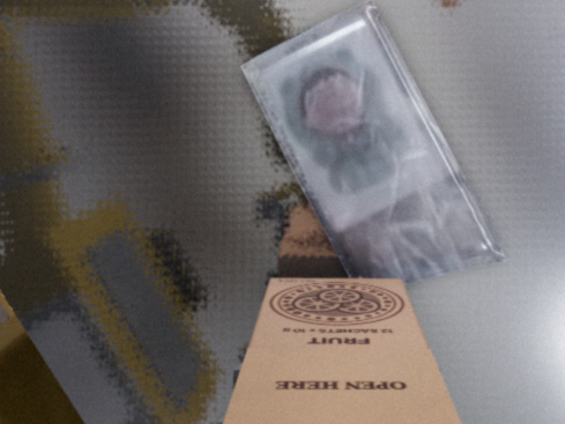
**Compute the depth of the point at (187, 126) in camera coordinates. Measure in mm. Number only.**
369

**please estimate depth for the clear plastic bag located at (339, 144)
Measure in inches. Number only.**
14.1

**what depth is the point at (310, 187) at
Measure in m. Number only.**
0.365

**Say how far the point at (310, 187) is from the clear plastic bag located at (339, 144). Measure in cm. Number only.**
2.9

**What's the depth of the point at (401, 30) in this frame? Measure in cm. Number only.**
35.1

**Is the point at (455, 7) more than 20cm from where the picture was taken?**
Yes.

